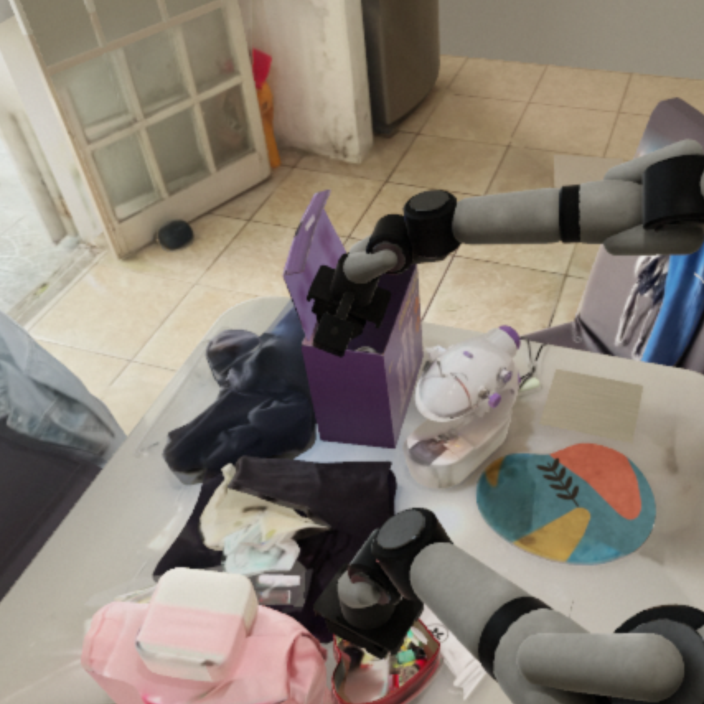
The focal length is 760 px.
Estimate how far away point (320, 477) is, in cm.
100.2
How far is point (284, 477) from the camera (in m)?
0.989
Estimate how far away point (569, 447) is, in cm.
112.8
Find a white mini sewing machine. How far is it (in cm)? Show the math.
Position in the image: (475, 422)
Opposite edges: (442, 487), (480, 334)
Size in pixels = sqrt((480 - 442)^2 + (487 - 334)^2) = 158 px
True size: about 22.1 cm
Distance = focal length * true size / size in pixels = 760 * 22.1 / 158 = 106.3 cm
